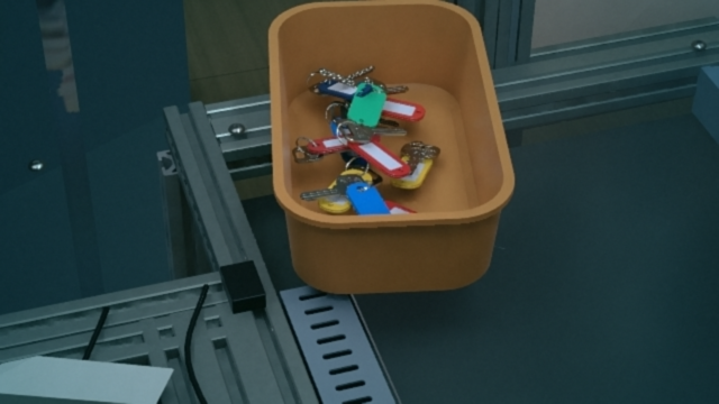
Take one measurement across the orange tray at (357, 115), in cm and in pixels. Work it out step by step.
Real size ≈ 15.0 cm
Opposite edges: (272, 150), (506, 142)
Size in pixels = √((506 - 272)² + (150 - 142)²) = 234 px
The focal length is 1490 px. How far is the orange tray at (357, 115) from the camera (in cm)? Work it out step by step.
Depth = focal length · real size / size in pixels = 1490 · 15.0 / 234 = 95.5 cm
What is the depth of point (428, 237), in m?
0.916
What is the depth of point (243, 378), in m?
0.901
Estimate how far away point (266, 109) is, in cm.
111.5
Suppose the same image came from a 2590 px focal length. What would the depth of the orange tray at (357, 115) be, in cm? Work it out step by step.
Depth = focal length · real size / size in pixels = 2590 · 15.0 / 234 = 166.0 cm
